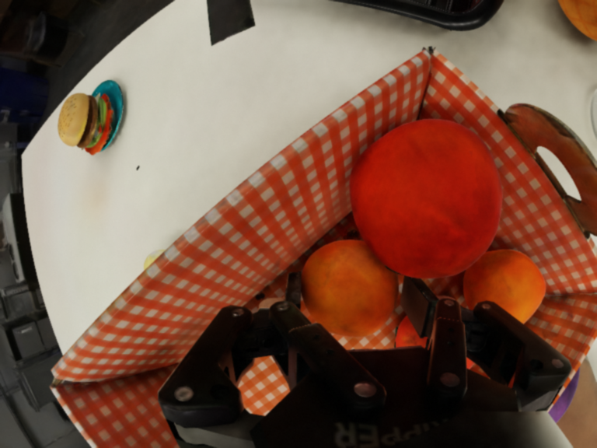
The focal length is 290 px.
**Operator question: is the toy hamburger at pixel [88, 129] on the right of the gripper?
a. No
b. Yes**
a.

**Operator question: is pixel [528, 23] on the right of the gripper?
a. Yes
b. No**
a.

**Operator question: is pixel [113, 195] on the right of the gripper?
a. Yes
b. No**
b.

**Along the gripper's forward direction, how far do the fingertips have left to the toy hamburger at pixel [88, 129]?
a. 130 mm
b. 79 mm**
a.

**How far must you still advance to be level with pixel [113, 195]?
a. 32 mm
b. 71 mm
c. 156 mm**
c.

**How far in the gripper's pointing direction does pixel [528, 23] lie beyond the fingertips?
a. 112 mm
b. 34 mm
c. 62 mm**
b.

